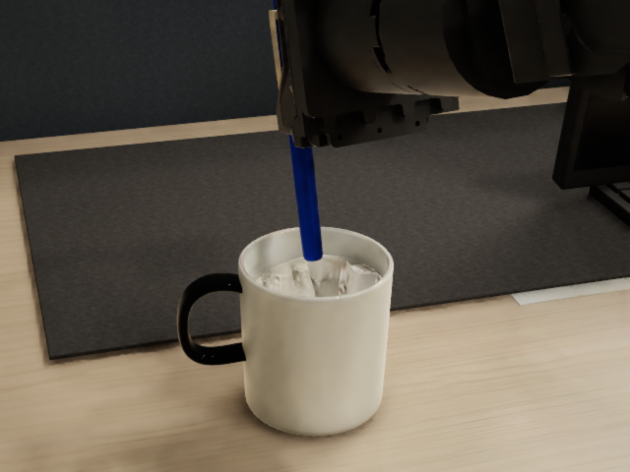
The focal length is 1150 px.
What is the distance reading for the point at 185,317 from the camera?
23.95 inches

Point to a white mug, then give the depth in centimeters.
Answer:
(295,387), 60.6 centimeters

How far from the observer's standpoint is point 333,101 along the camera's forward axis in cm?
50.2

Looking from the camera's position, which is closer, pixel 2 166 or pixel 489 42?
pixel 489 42

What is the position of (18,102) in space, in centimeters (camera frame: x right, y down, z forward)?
(-25.3, -11.4, 98.0)

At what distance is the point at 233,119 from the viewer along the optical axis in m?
1.045

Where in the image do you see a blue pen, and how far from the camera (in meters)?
[310,201], 0.606 meters

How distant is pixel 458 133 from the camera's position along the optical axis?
39.78 inches

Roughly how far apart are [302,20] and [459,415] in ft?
0.854

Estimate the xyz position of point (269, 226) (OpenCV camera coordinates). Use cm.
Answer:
(-3.3, -0.7, 84.0)

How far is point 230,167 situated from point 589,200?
285mm

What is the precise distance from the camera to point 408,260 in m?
0.797

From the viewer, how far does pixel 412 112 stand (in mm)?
520

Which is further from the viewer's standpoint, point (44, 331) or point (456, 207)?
point (456, 207)

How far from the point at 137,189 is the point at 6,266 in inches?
5.55

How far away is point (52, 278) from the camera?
76.6 cm

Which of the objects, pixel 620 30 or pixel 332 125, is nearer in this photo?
pixel 620 30

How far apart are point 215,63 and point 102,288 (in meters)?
0.327

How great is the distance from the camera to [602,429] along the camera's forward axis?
0.634m
